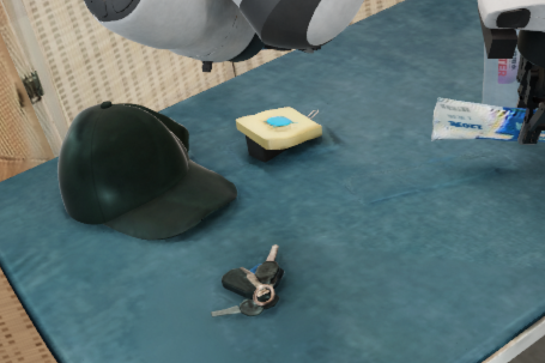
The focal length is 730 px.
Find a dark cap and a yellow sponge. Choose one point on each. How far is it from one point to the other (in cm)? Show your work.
Dark cap: pixel (156, 183), depth ~ 94.1 cm
Yellow sponge: pixel (282, 125), depth ~ 101.5 cm
Gap in the image plane ~ 18.8 cm
Depth gap = 101.5 - 94.1 = 7.4 cm
Straight-line distance = sqrt(gap in the image plane**2 + depth gap**2) = sqrt(18.8**2 + 7.4**2) = 20.2 cm
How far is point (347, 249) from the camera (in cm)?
84.2
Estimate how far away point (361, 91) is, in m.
1.15
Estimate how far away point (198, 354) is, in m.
0.75
